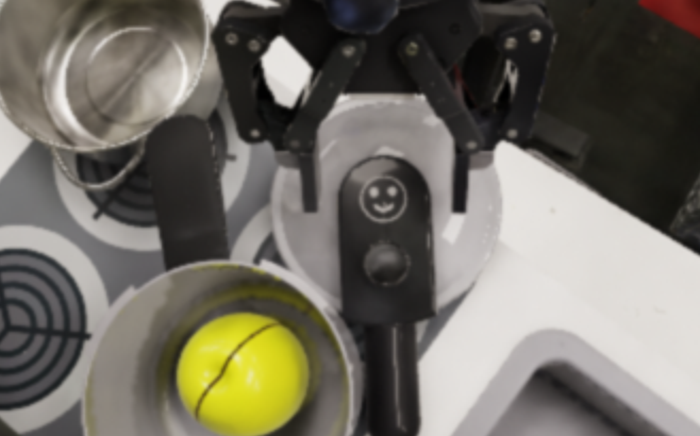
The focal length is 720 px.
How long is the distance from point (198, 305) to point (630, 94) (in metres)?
1.67

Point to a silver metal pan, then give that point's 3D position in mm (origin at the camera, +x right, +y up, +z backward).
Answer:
(101, 64), at (-150, 93, -436)

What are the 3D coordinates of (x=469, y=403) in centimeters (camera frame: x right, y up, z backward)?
(6.5, -10.0, -38.9)

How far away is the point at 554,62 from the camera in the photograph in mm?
1846

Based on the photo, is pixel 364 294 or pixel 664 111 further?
pixel 664 111

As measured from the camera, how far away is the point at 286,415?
1.172 feet

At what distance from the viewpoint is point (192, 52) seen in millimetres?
432

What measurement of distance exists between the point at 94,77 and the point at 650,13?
69.01 inches

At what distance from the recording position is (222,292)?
405 mm

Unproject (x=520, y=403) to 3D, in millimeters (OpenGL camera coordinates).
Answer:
(108, -117, -455)

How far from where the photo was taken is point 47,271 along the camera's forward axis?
1.379 feet

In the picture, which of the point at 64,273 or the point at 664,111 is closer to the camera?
the point at 64,273

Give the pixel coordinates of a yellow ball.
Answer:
(279, 386)

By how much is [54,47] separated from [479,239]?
0.28 metres

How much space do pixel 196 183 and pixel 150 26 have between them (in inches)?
5.88

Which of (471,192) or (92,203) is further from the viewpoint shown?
(92,203)

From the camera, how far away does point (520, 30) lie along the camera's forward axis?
286mm

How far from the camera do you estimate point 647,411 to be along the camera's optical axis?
1.241 ft

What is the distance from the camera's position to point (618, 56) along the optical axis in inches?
72.23
